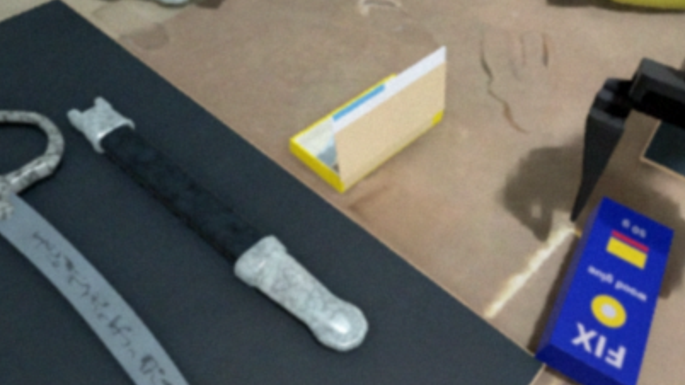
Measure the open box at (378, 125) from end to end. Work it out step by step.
Real size ~ 12.3 cm
Endpoints: (311, 168), (444, 84)
Size in the image = sqrt((444 - 311)**2 + (168 - 84)**2) = 157 px
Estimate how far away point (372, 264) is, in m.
0.357
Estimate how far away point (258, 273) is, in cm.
33.0
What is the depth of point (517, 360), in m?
0.325
